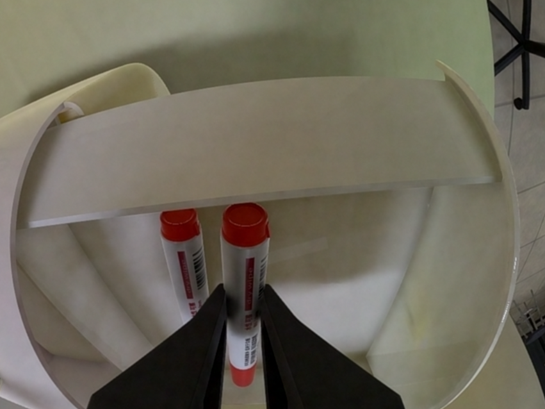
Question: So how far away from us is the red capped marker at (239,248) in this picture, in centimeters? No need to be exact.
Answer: ~8 cm

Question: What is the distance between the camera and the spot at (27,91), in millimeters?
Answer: ~197 mm

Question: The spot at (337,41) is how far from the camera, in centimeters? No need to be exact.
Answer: ~21 cm

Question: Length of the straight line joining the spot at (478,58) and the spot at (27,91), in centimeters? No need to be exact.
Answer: ~46 cm

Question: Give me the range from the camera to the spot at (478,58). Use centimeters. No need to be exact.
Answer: ~22 cm

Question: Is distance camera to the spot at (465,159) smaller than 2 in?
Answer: no

